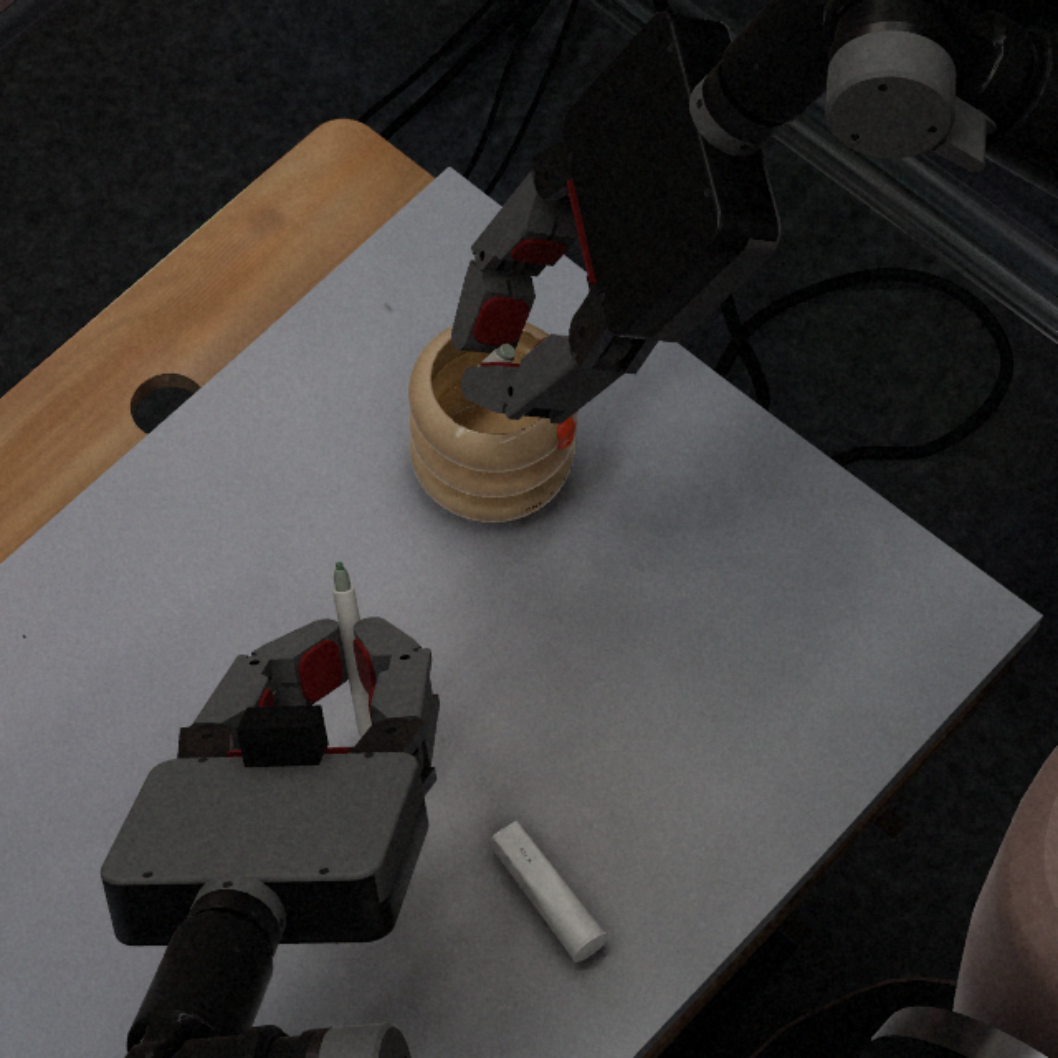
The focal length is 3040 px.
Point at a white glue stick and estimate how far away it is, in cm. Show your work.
Location: (519, 845)
Edge pixels: (500, 830), (565, 914)
Apparent size = sqrt((565 - 500)**2 + (914 - 830)**2) = 106 px
Physical size ~ 6.5 cm
Depth = focal length * physical size / apparent size = 3040 * 6.5 / 106 = 186.4 cm
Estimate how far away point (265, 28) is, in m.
2.845
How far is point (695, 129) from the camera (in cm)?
156.6
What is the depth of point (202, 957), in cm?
141.1
